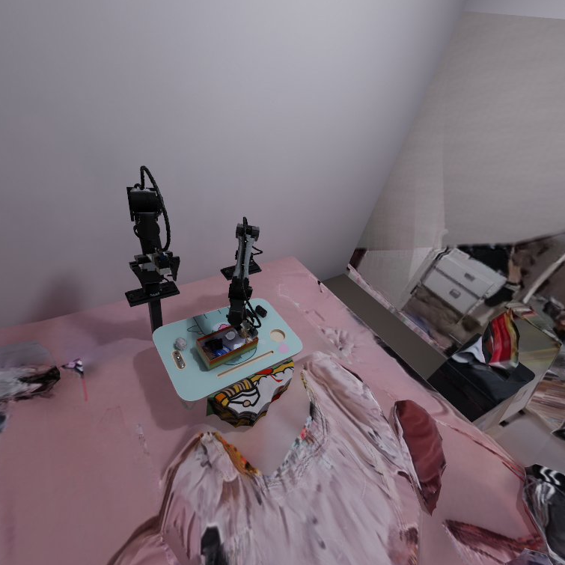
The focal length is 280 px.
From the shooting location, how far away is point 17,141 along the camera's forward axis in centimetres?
95.8

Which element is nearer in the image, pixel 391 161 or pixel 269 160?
pixel 269 160

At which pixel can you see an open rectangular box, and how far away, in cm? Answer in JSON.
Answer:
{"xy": [235, 346], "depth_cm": 124.8}

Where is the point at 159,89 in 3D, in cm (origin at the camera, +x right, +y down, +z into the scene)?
(-49.3, -76.9, 110.4)

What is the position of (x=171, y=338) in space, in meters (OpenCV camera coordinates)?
(-0.490, 0.250, 1.214)

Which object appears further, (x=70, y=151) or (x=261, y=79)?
(x=261, y=79)

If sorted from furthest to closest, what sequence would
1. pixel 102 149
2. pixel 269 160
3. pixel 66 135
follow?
pixel 269 160, pixel 102 149, pixel 66 135

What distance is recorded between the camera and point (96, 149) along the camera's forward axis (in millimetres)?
1101

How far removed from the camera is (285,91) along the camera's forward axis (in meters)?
1.42

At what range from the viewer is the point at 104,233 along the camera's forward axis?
1316 mm

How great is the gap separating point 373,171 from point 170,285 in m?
1.86

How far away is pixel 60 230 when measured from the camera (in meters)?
1.20

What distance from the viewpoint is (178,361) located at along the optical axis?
1144 millimetres

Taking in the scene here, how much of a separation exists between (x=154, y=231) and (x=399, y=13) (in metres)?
1.85

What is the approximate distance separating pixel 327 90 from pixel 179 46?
0.84m

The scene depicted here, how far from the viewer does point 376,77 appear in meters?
1.71

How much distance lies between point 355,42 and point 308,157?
60.7cm

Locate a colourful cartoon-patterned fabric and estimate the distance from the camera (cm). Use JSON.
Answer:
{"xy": [235, 398], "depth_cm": 102.3}

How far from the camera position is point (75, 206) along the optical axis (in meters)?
1.18
